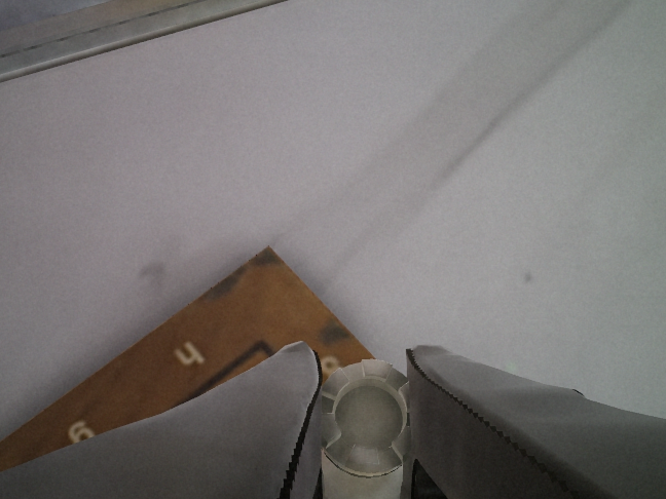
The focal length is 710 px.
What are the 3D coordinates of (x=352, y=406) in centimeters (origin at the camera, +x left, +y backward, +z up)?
(-0.2, -7.2, -1.6)

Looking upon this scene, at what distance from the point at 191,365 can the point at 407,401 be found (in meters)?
0.08

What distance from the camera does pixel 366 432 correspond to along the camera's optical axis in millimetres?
71

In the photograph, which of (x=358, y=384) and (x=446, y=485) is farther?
(x=358, y=384)

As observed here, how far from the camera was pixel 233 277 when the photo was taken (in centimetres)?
15.4

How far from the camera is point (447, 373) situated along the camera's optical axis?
0.06 metres

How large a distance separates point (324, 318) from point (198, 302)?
0.089 feet

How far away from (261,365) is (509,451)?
32 millimetres

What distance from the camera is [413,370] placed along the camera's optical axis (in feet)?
0.21

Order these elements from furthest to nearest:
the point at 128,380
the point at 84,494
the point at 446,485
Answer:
the point at 128,380
the point at 446,485
the point at 84,494

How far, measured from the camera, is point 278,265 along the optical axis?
0.16 meters

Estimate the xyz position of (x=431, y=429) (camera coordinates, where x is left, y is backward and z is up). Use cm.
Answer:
(-0.8, -5.6, -1.4)

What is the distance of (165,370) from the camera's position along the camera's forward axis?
144mm

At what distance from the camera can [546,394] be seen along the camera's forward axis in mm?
46

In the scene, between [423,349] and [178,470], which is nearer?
[178,470]

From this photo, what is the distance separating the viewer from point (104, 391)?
0.464ft

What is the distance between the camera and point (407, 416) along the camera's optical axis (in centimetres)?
7.0

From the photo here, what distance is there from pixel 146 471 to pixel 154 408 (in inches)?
4.57

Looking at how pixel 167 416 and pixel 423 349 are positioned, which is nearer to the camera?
pixel 167 416

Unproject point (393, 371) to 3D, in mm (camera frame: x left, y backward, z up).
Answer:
(-6, -72, -13)

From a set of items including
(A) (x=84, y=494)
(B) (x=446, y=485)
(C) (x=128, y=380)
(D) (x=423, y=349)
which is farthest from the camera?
(C) (x=128, y=380)

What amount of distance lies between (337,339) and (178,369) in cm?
3.3
